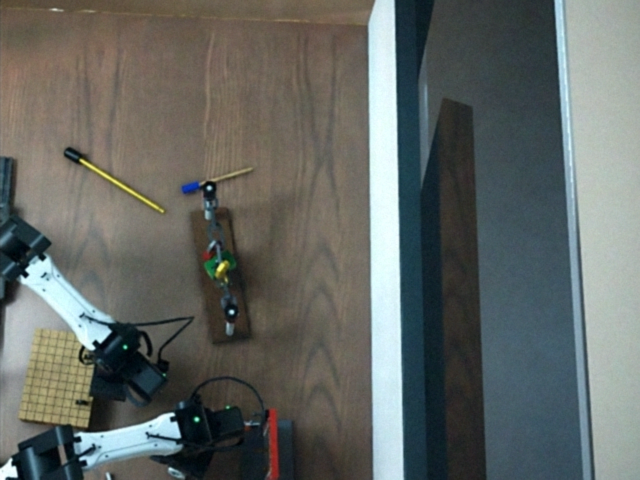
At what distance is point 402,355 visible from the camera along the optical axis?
1.974m

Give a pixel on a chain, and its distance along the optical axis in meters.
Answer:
[213,195], 2.219 meters

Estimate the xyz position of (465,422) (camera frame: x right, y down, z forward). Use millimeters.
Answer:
(206, 259, 1643)

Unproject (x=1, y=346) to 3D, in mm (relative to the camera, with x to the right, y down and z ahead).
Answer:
(-629, 210, 2290)

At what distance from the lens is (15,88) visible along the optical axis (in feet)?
8.010

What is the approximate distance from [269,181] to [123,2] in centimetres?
49.4

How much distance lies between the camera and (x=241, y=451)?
2.280 m

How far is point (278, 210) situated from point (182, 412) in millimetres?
609

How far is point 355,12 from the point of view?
98.73 inches

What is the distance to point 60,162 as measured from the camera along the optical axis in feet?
7.895

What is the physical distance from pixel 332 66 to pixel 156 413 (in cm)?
83.6

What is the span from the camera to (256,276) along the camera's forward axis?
2380mm

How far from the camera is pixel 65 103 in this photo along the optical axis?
2443 mm

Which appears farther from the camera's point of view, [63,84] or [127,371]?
[63,84]

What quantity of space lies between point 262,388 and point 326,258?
302mm

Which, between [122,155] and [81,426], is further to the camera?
[122,155]

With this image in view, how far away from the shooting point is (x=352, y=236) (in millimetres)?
2424

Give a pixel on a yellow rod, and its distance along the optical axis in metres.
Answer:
(73,158), 2.391 metres

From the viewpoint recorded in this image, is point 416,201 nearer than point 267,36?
Yes
